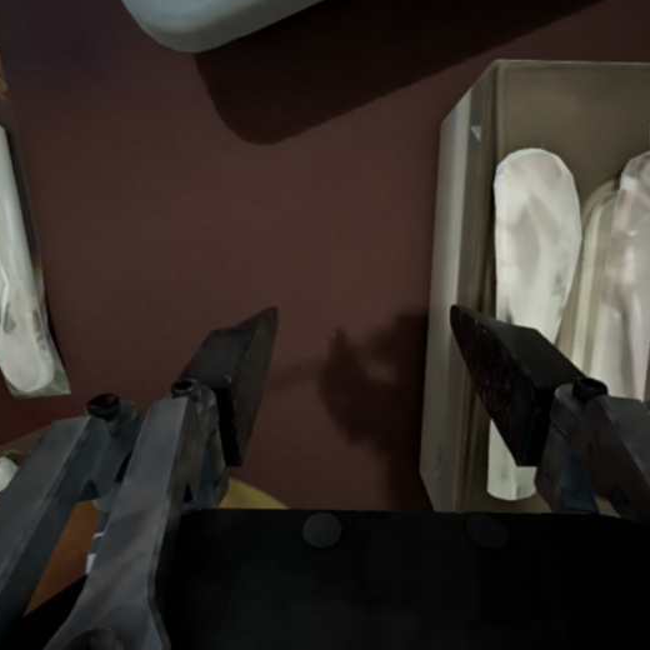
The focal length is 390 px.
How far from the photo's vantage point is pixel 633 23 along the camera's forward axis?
22.2 cm

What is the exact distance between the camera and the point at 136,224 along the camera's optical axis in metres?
0.252

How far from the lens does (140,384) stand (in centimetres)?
27.1

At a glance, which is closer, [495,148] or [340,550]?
[340,550]

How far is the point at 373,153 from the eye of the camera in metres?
0.240

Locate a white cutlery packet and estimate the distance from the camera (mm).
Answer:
(534, 285), 152 mm

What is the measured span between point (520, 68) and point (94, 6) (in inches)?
9.62

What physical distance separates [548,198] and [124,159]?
23.9 cm

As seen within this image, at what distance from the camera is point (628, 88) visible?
15.9 centimetres

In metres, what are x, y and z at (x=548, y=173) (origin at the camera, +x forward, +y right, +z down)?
(0.150, 0.088, -0.060)

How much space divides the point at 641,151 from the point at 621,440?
0.174 meters

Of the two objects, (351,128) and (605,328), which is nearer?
(605,328)

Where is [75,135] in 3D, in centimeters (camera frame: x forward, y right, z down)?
(24.3, -15.5, -11.8)

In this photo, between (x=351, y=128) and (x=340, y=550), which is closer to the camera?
(x=340, y=550)

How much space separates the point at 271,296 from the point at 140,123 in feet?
0.439

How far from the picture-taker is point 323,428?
273 millimetres

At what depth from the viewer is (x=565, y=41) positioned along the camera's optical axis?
225 millimetres

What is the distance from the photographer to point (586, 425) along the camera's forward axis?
0.204 feet
